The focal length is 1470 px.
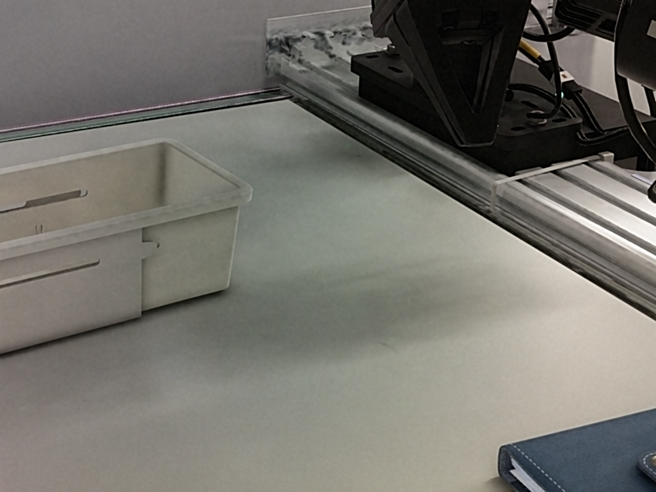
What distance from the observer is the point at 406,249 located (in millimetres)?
886

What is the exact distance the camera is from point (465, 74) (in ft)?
3.341

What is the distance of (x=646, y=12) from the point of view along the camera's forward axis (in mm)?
467

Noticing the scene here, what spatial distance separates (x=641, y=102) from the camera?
3.736ft

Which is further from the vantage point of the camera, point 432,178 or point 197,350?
point 432,178

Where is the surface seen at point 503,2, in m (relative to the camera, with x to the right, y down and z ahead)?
(0.090, -0.125, 0.752)

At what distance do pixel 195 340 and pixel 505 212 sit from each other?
0.903ft

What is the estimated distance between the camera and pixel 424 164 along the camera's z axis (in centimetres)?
103.6

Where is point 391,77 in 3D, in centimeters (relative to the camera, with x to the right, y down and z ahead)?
(4.6, -12.3, 107.1)

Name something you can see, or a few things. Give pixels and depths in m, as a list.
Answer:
- white rectangular bin (121,255): 0.768 m

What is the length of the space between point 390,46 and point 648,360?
42.6 cm

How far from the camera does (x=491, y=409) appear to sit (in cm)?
71.5

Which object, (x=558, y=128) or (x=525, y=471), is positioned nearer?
(x=525, y=471)

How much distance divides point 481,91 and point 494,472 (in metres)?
0.208

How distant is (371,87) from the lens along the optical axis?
3.620ft

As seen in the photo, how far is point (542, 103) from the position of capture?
3.356ft

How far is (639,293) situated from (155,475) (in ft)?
1.115
